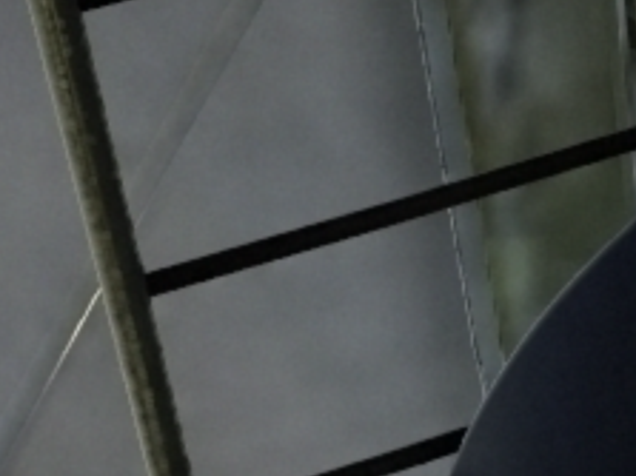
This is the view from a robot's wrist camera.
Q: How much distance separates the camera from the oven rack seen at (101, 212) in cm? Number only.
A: 13.3
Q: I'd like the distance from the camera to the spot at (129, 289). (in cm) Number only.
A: 13.7
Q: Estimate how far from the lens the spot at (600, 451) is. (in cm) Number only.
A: 12.6
